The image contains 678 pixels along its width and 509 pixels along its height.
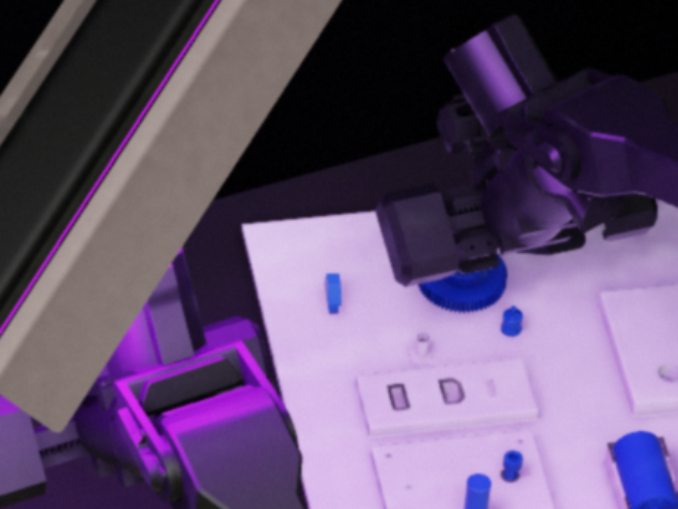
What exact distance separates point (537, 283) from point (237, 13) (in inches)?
31.44

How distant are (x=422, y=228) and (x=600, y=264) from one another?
0.203 meters

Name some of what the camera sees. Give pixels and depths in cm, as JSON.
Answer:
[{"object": "large blue cylinder", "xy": [652, 495], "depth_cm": 290.4}]

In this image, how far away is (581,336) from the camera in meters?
3.047

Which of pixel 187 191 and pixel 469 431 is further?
pixel 469 431

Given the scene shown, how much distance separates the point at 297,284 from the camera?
10.068ft

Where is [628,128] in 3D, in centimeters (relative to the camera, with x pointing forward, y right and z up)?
(277.4, 18.2, 7.9)

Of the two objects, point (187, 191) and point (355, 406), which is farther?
point (355, 406)

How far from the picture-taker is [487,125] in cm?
287.9

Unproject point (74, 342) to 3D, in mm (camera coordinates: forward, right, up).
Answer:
(2284, -137, -45)

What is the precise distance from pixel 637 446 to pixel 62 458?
557 mm

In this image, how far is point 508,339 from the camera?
3.042m

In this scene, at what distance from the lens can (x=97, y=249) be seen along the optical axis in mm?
2290

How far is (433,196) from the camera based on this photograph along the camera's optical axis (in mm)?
2949

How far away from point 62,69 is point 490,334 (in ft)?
2.671

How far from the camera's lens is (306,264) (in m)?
3.083

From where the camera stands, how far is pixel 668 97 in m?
3.228

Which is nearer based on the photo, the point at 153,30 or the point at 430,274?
the point at 153,30
